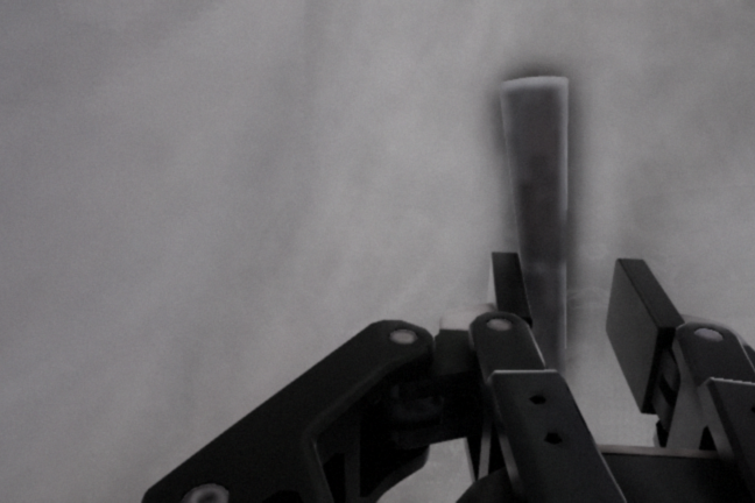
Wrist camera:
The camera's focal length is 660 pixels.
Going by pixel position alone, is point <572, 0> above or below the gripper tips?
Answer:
Above.
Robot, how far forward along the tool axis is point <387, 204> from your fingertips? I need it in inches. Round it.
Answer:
1 in.
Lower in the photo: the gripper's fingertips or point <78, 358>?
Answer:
Point <78, 358>.
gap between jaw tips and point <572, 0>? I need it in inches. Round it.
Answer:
3 in.
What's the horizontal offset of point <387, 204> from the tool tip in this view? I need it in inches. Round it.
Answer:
Left by 2 in.
